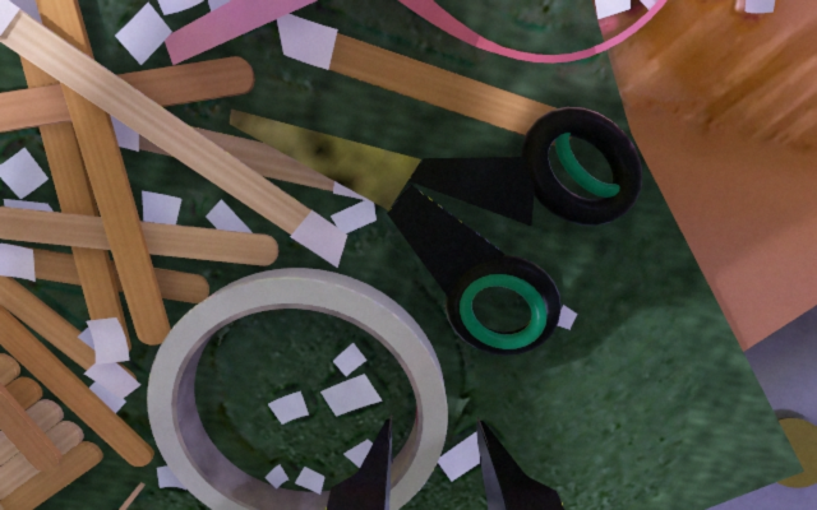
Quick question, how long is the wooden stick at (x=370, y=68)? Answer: Approximately 7.6 centimetres
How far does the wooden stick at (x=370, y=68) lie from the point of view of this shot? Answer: Approximately 10.6 centimetres
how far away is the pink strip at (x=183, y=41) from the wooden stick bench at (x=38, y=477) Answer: Approximately 15.7 centimetres
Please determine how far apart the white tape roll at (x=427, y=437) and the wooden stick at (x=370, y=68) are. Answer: Approximately 11.5 centimetres
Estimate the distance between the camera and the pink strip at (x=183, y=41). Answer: Approximately 10.3 centimetres
